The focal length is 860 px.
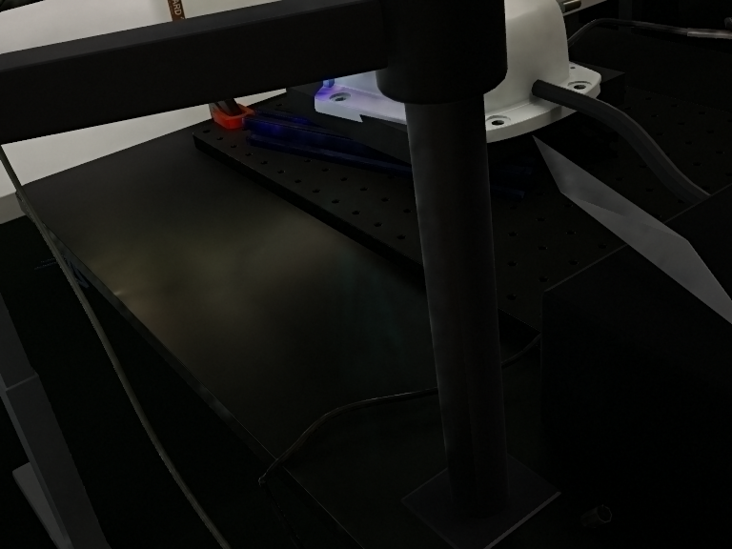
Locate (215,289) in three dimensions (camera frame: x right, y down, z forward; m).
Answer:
(-0.098, 0.010, 0.562)

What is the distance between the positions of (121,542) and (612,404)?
1.346 meters

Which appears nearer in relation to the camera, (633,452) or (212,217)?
(633,452)

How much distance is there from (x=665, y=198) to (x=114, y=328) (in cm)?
177.4

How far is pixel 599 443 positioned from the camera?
15.27 inches

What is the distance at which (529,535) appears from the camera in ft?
1.193

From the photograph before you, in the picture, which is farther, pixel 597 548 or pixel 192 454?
pixel 192 454

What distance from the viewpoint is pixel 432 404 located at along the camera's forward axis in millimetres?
441

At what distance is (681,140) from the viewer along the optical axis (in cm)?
63.5

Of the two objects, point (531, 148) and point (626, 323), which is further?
point (531, 148)

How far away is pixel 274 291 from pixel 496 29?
321mm

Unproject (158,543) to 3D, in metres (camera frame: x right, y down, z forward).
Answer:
(-0.364, 0.473, 1.517)

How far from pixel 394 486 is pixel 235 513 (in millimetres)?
1231

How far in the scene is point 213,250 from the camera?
606 millimetres

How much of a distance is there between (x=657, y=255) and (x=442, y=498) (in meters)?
0.141

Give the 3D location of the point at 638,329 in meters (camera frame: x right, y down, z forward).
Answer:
(0.110, 0.022, 0.349)

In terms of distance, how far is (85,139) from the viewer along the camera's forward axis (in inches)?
34.37

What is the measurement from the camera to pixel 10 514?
1624mm

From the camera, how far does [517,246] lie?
537 mm

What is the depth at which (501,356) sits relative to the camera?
1.531ft

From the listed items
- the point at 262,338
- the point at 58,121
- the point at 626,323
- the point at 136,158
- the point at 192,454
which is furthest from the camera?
the point at 192,454

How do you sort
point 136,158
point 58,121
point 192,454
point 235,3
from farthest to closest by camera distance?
point 192,454 → point 235,3 → point 136,158 → point 58,121

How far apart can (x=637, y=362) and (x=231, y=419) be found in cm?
21.7
